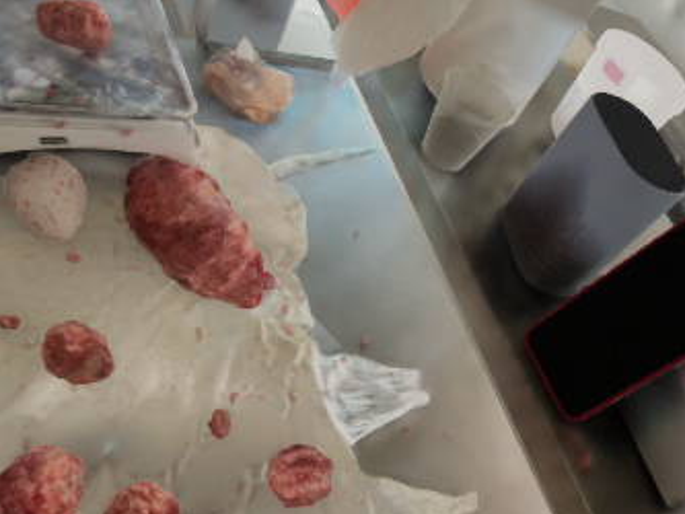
Q: I'd like to know which is nearer the camera: the phone at column 669, row 295 or the weighing pan at column 134, row 87.
A: the phone
Q: what depth is the dark canister at column 599, row 153 at
Measure in mm. Spell it out.
A: four hundred sixteen millimetres
Q: what depth is point column 669, row 292 at
Measure in mm. Spell it out.
A: three hundred seventy-two millimetres
